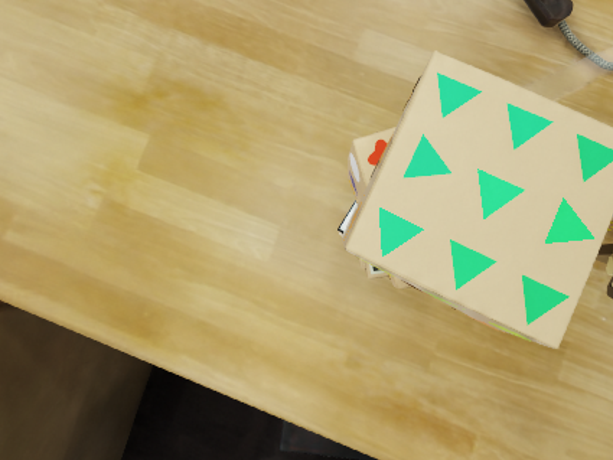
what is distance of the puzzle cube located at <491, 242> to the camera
0.110 m
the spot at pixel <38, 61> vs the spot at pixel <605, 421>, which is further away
The spot at pixel <38, 61>
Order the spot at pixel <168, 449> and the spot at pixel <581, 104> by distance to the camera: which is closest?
The spot at pixel <581, 104>
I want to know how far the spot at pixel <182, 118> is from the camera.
0.353 m
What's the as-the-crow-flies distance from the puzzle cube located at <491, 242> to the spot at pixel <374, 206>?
0.029 m
